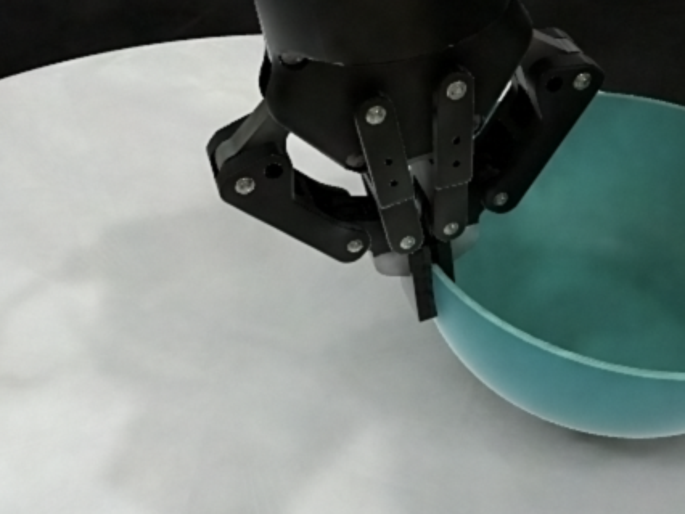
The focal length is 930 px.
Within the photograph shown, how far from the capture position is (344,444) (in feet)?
1.207

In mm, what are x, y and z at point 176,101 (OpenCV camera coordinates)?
(-100, -93, 557)

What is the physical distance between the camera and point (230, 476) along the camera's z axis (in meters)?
0.358

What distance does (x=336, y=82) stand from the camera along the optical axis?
0.270 meters

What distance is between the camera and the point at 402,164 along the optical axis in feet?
0.945

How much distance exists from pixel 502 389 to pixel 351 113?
12.4 centimetres

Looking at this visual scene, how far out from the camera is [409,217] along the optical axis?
1.011 ft

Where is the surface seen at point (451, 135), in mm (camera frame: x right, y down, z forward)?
(33, -37, 286)

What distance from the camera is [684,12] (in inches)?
82.00

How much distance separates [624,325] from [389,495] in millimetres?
131

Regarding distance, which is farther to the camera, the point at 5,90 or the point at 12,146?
the point at 5,90

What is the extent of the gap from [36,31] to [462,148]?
1.987 m

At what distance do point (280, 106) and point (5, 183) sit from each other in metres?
0.282

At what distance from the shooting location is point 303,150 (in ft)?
1.699

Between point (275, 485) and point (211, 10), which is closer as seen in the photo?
point (275, 485)

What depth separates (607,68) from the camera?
1.912 metres

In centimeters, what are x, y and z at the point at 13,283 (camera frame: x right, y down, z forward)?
(-15.7, 1.3, 44.2)

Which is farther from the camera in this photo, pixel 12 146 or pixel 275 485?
pixel 12 146

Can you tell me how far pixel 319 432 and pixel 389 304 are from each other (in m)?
0.079

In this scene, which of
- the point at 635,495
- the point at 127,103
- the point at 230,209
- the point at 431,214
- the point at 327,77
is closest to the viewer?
the point at 327,77

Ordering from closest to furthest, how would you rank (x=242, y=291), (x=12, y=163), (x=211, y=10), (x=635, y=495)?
(x=635, y=495)
(x=242, y=291)
(x=12, y=163)
(x=211, y=10)

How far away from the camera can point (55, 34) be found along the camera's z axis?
206.7 cm

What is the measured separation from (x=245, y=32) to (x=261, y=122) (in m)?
1.842
